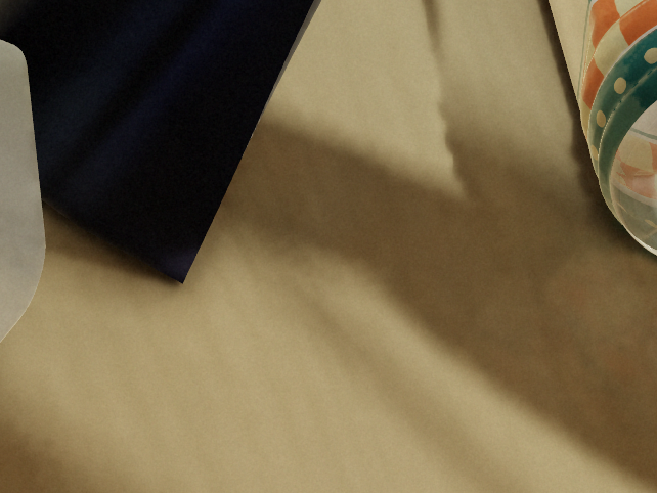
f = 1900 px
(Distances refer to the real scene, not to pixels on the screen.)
Euclidean the spot at column 166, row 421–the spot at column 557, row 139	7.0 inches
the spot at column 166, row 421 z distance from camera	12.4 inches
closest between the spot at column 557, row 139 and the spot at column 133, row 245	the spot at column 133, row 245
the spot at column 283, row 205 or the spot at column 243, row 463 farther away	the spot at column 283, row 205
the spot at column 607, row 55 range from camera	17.3 inches
the spot at column 67, row 27 depth (from camera)	12.2 inches
